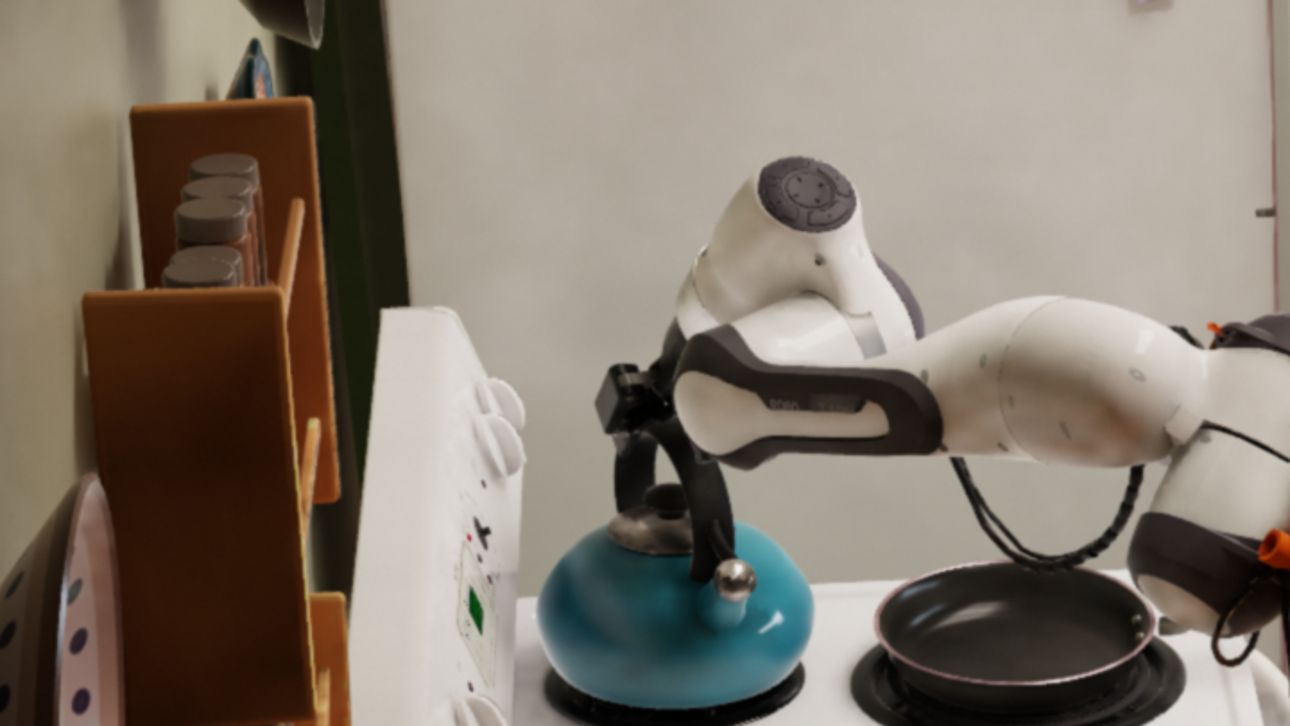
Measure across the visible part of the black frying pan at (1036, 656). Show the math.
Physical size ≈ 20.0 cm
Edge pixels: (878, 636), (1151, 636)
Size in pixels = 1151 − 878 = 273 px
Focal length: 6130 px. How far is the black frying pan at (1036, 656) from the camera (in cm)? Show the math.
Distance from the camera = focal length × physical size / size in pixels = 6130 × 20.0 / 273 = 449.1 cm
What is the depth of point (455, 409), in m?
4.46
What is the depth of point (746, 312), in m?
4.27
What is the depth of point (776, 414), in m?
4.13
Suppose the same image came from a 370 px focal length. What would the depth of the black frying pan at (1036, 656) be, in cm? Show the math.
Distance from the camera = focal length × physical size / size in pixels = 370 × 20.0 / 273 = 27.1 cm
